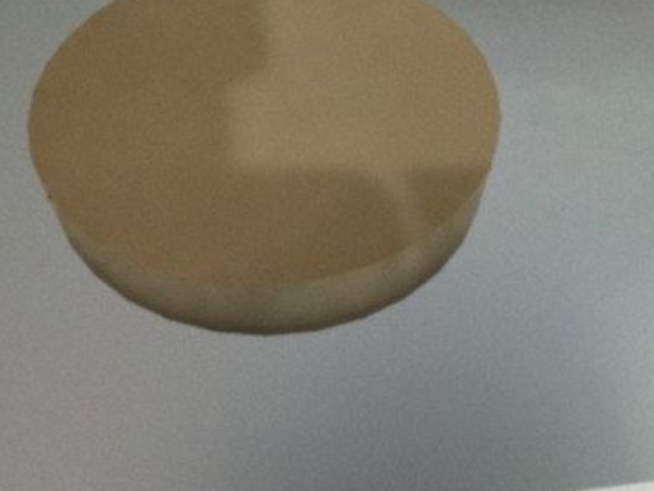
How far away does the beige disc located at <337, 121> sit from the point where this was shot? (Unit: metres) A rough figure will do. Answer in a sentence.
Relative to the camera, the beige disc located at <337, 121> sits at a depth of 0.14 m.

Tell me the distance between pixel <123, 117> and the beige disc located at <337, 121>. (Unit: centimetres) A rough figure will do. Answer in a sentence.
As the crow flies, pixel <123, 117> to the beige disc located at <337, 121> is 4 cm.

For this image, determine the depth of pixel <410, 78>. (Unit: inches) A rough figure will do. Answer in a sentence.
In this image, the depth of pixel <410, 78> is roughly 6 in.

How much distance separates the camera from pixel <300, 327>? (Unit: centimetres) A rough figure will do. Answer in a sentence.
The camera is separated from pixel <300, 327> by 13 cm.

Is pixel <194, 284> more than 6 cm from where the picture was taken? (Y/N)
Y.

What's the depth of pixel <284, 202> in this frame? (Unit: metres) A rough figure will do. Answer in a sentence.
From where the picture was taken, pixel <284, 202> is about 0.13 m away.

